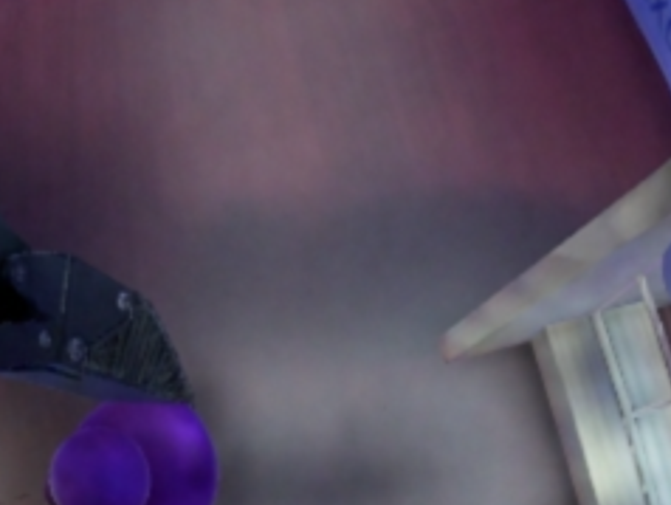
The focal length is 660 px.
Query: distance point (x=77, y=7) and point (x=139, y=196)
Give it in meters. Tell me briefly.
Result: Best guess: 0.143 metres.
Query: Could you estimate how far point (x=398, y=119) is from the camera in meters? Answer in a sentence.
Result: The camera is 0.320 metres from point (x=398, y=119).
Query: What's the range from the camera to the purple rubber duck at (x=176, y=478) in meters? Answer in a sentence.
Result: The depth is 0.169 metres.
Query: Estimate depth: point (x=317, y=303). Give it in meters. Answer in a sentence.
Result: It's roughly 0.288 metres from the lens.
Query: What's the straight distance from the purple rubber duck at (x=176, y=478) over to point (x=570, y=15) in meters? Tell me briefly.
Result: Approximately 0.318 metres.
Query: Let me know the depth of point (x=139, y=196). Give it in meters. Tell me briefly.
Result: Somewhere near 0.310 metres.
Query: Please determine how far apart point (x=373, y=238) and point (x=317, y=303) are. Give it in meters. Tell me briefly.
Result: About 0.039 metres, straight-line.
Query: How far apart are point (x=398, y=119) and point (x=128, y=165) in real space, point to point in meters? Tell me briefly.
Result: Looks like 0.135 metres.
